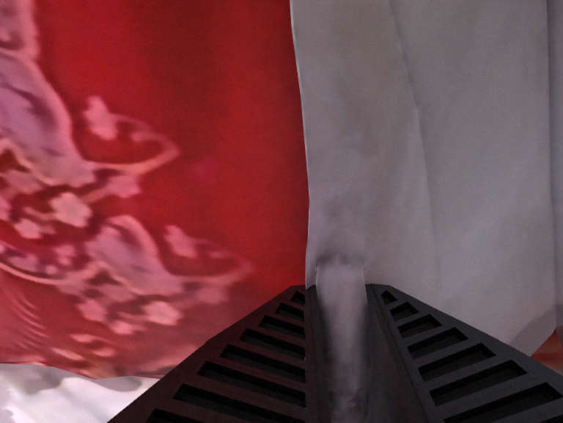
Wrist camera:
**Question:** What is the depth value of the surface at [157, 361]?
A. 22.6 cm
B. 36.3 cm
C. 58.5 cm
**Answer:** A. 22.6 cm

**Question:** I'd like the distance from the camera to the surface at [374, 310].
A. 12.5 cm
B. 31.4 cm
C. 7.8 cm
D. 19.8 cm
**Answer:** C. 7.8 cm

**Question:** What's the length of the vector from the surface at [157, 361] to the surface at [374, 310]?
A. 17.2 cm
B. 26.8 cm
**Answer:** A. 17.2 cm

